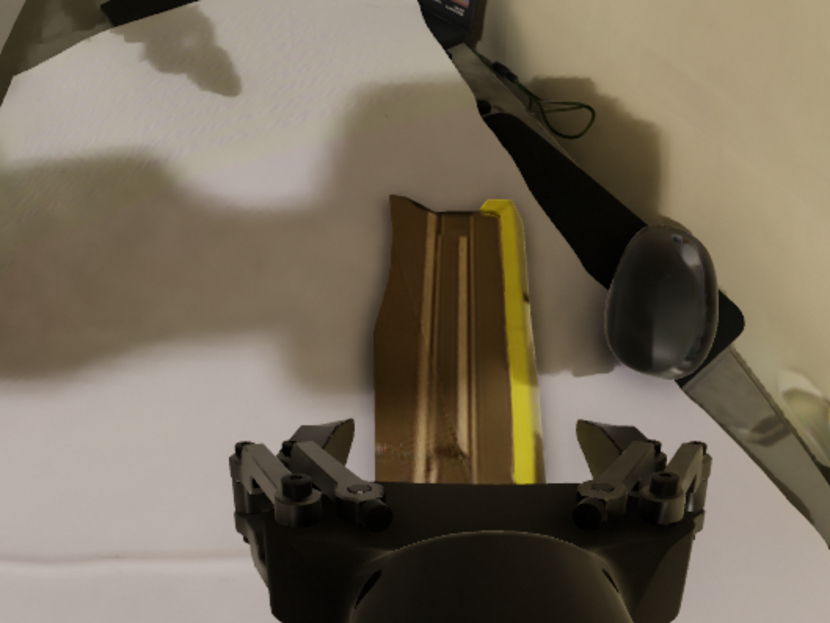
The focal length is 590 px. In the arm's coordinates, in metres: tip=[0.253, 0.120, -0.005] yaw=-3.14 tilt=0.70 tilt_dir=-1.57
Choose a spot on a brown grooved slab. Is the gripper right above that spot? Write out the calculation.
Brown grooved slab: pixel (473, 413)
Going straight down, the gripper lands at: (463, 446)
Error right in the picture ≈ 0.004 m
Error up in the picture ≈ 0.016 m
Picture right, in the arm's axes = (cos(yaw), sin(yaw)) = (cos(-3.14), sin(-3.14)) = (-1.000, -0.002)
Picture up, in the arm's axes = (-sin(yaw), cos(yaw)) = (0.002, -1.000)
Move = error right · picture right + error up · picture up = 0.004 · (-1.000, -0.002) + 0.016 · (0.002, -1.000) = (-0.004, -0.016) m
New position = tip + move = (0.253, 0.120) + (-0.004, -0.016) = (0.249, 0.104) m
Distance to move = √((-0.004)² + (-0.016)²) = 0.016 m
Lined up (within 0.02 m)? 0.016 < 0.02, so yes
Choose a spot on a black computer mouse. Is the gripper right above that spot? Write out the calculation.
Black computer mouse: pixel (669, 283)
Going straight down, the gripper lands at: (463, 446)
Error right in the picture ≈ 0.100 m
Error up in the picture ≈ 0.072 m
Picture right, in the arm's axes = (cos(yaw), sin(yaw)) = (cos(-3.14), sin(-3.14)) = (-1.000, -0.002)
Picture up, in the arm's axes = (-sin(yaw), cos(yaw)) = (0.002, -1.000)
Move = error right · picture right + error up · picture up = 0.100 · (-1.000, -0.002) + 0.072 · (0.002, -1.000) = (-0.100, -0.072) m
New position = tip + move = (0.253, 0.120) + (-0.100, -0.072) = (0.153, 0.048) m
Distance to move = √((-0.100)² + (-0.072)²) = 0.123 m
Lined up (within 0.02 m)? 0.123 ≥ 0.02, so no
